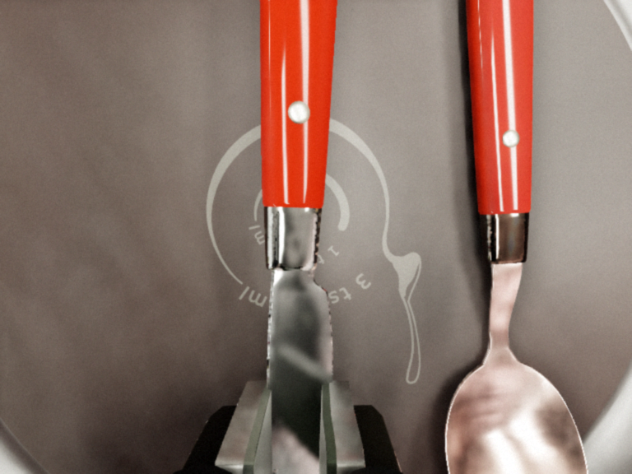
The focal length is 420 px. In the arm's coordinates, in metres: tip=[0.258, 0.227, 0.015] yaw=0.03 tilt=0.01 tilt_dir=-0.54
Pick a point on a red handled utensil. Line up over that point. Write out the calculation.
Red handled utensil: at (518, 423)
Going straight down, the gripper lands at: (302, 376)
Error right in the picture ≈ 0.068 m
Error up in the picture ≈ -0.014 m
Picture right, in the arm's axes = (cos(yaw), sin(yaw)) = (cos(0.03), sin(0.03)) = (1.000, 0.030)
Picture up, in the arm's axes = (-sin(yaw), cos(yaw)) = (-0.030, 1.000)
Move = error right · picture right + error up · picture up = 0.068 · (1.000, 0.030) + (-0.014) · (-0.030, 1.000) = (0.068, -0.012) m
Target = tip + move = (0.258, 0.227) + (0.068, -0.012) = (0.326, 0.215) m
Distance to move = √(0.068² + (-0.012)²) = 0.069 m
Lined up before the move (within 0.02 m)? 0.069 ≥ 0.02, so no
